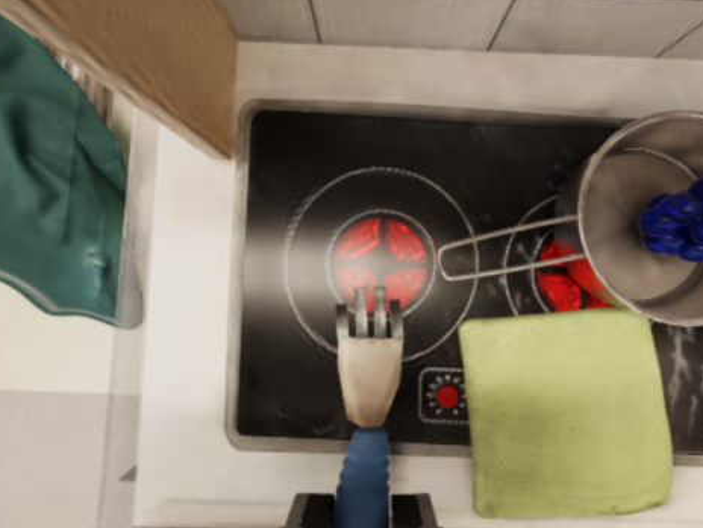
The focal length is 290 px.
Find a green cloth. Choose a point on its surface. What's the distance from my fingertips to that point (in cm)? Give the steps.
Where the fingertips would meet: at (363, 506), depth ≈ 11.5 cm
Green cloth: at (531, 414), depth ≈ 15.6 cm
Ahead = object depth - fingertip depth = 15.6 - 11.5 = 4.1 cm
Right of the fingertips ≈ 8.8 cm
Down from the fingertips ≈ -1.5 cm
Distance = sqrt(ahead^2 + right^2 + down^2) = sqrt(4.1^2 + 8.8^2 + (-1.5)^2) = 9.8 cm
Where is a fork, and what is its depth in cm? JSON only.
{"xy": [362, 383], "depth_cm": 11.0}
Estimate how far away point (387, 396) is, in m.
0.110
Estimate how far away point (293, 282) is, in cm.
16.3
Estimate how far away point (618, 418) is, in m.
0.155
